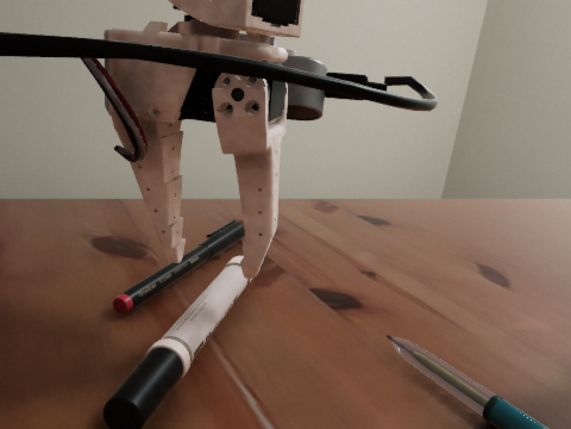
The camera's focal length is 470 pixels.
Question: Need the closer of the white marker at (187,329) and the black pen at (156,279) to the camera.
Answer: The white marker

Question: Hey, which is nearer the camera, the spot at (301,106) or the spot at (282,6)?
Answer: The spot at (282,6)

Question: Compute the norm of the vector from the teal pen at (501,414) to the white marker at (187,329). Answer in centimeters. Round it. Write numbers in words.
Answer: Thirteen centimetres

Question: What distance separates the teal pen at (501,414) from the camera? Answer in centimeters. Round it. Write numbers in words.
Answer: Eighteen centimetres

